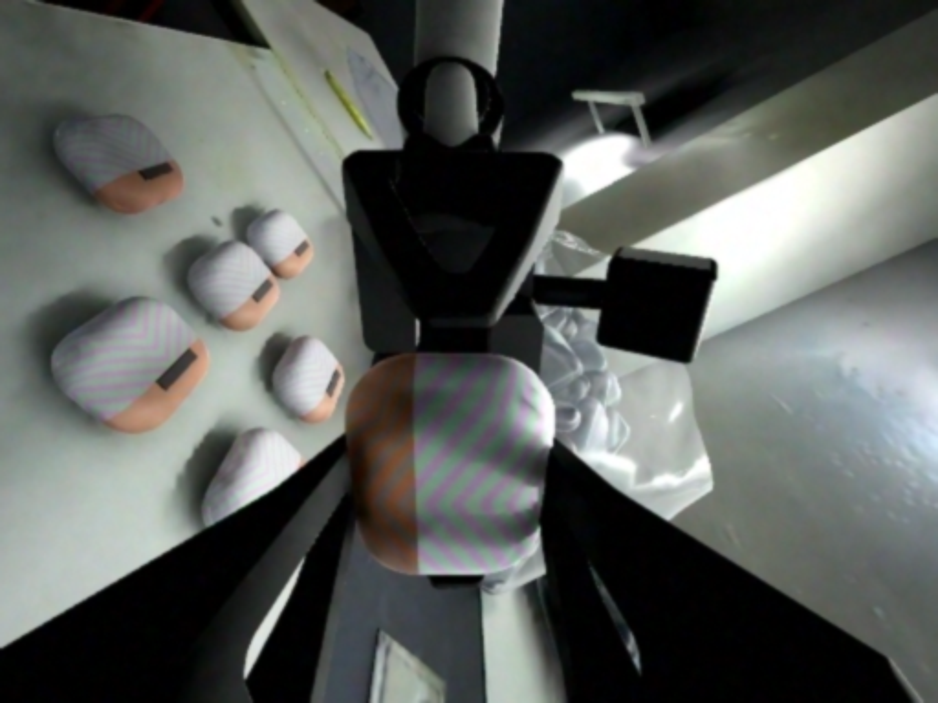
required lateral move for the point at (109, 381): left
the point at (189, 55) target offset from fingertips (mm): 208 left, then 100 up, then 361 forward
L/R of the point at (101, 255) w.r.t. gripper: left
the small rounded block at (284, 246) axial distance ahead of gripper (mm): 242
the small rounded block at (284, 246) lateral position vs fingertips (mm): 119 left
Wrist camera up/down from the gripper axis toward the point at (101, 255): up
